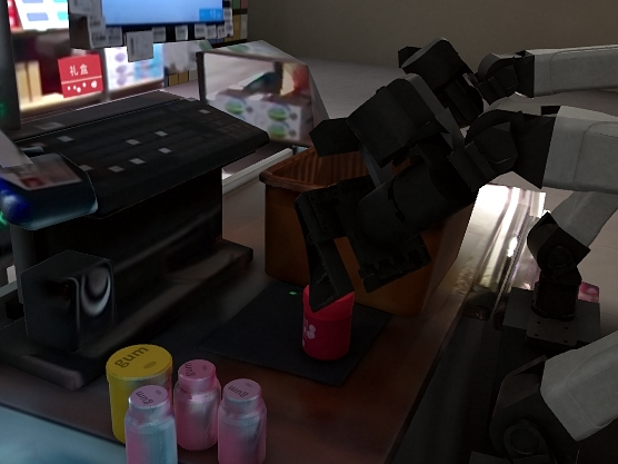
Depth reading at the small black speaker seen at (55, 317), in millimetres?
Close to 819 mm.
Depth reading at point (223, 7), in millimetres?
Close to 1133 mm.
Depth reading at the black slab seen at (263, 326), in millimetres?
Close to 955 mm.
Depth reading at the pink container seen at (152, 442), in millimetres?
Close to 651 mm.
Depth reading at the keyboard seen at (198, 129), in millimetres?
Close to 1004 mm.
Depth reading at point (427, 176), in millimetres?
Close to 546 mm.
